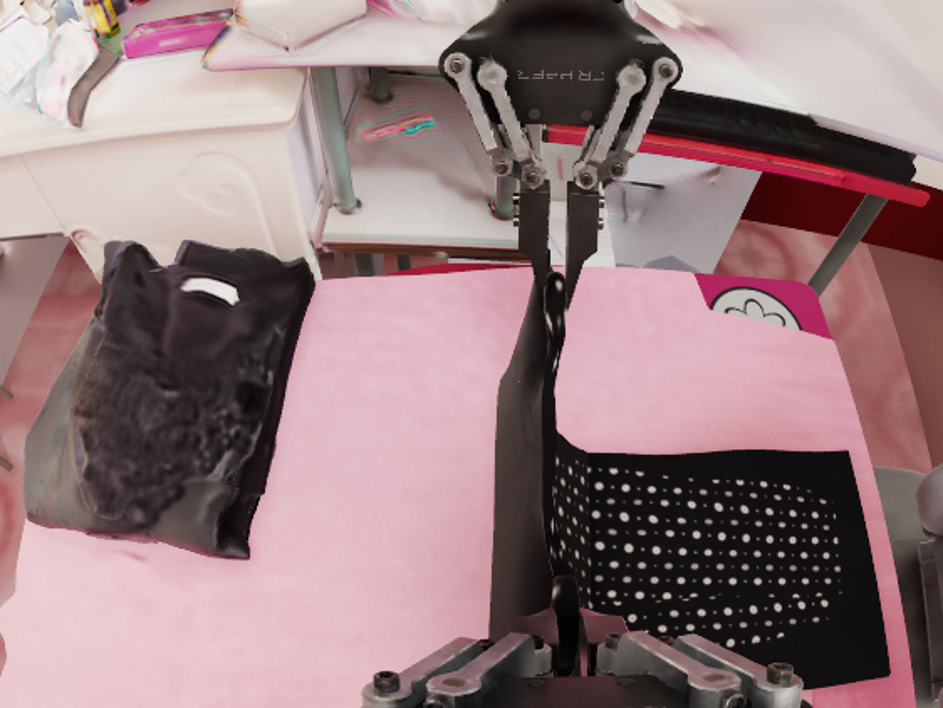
side offset from the jaws to the folded dark garment at (180, 374)	left 31.8 centimeters
TCP advance needed to reach the folded dark garment at (180, 374)	24.9 centimeters
